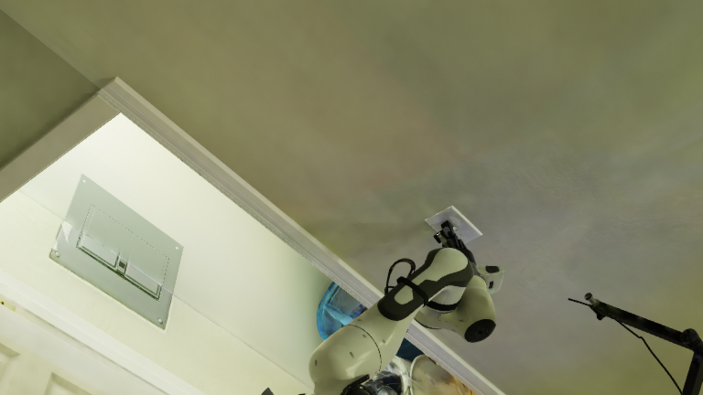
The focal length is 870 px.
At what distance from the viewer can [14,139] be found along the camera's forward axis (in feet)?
6.358

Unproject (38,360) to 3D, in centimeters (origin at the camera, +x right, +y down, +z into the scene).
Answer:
(-84.5, 44.2, 234.9)

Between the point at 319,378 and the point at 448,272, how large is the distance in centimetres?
34.9

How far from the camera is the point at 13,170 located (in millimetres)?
1989

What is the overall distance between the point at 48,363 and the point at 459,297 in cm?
122.5

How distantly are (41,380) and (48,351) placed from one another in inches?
3.55

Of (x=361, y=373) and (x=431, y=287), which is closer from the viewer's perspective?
(x=361, y=373)

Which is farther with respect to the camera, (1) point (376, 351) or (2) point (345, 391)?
(1) point (376, 351)

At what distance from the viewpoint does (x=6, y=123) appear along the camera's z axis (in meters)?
1.907

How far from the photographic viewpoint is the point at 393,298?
5.434 feet

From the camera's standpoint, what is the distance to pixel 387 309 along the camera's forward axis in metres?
1.638

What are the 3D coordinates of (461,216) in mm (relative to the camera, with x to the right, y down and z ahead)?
(261, 44, 2057)

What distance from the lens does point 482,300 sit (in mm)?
1808

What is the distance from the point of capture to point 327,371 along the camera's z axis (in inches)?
60.98

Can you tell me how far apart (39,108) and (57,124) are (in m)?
0.050

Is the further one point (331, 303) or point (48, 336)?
point (331, 303)

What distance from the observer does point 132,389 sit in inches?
100.72
